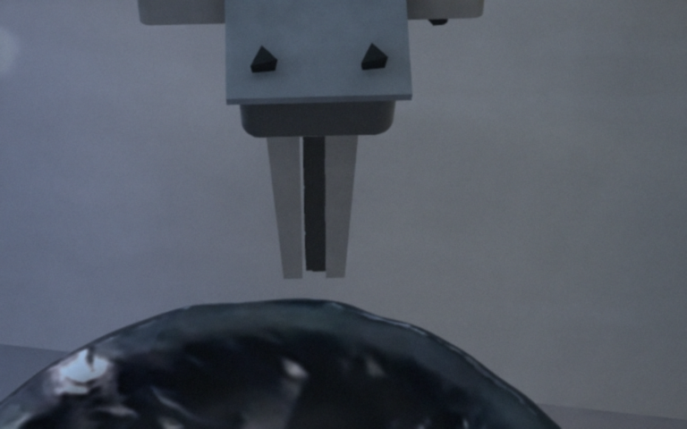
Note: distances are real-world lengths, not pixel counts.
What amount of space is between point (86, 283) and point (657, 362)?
0.31 meters

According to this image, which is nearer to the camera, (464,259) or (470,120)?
(470,120)

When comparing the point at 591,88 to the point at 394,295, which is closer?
the point at 591,88

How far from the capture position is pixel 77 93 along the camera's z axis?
2.031 ft

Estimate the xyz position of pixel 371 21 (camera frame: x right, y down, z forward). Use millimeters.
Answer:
(4, -29, 208)

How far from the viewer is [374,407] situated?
525 mm

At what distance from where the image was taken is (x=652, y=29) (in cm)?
55.6

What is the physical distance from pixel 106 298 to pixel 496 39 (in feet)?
0.94

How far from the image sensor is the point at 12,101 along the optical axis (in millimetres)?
628

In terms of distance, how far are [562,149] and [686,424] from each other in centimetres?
24.6

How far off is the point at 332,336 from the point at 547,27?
0.16 metres

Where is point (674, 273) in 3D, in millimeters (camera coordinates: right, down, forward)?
(161, 29, 683)

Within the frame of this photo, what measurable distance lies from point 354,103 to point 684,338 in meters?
0.55

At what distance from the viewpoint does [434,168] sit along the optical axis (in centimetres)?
63.7

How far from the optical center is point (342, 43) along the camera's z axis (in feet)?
0.68

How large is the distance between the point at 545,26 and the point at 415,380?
0.16 m

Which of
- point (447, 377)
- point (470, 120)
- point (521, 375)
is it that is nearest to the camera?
point (447, 377)

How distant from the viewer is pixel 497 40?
0.57m

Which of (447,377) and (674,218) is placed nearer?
(447,377)

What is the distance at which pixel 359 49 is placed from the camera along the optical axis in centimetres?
20.6

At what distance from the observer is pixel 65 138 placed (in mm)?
645

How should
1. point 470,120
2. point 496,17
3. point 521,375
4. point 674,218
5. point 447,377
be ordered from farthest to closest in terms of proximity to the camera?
1. point 521,375
2. point 674,218
3. point 470,120
4. point 496,17
5. point 447,377

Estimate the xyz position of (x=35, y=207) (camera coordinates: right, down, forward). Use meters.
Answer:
(-0.152, -0.003, 0.690)
